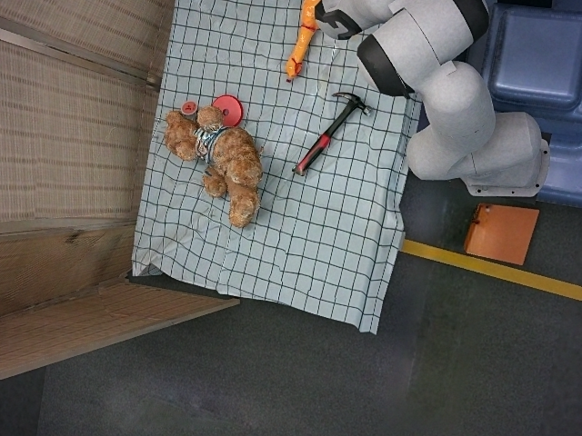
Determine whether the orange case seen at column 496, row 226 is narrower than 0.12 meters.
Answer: no
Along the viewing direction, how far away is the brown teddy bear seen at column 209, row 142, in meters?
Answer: From where the picture was taken, the brown teddy bear seen at column 209, row 142 is about 1.82 meters away.
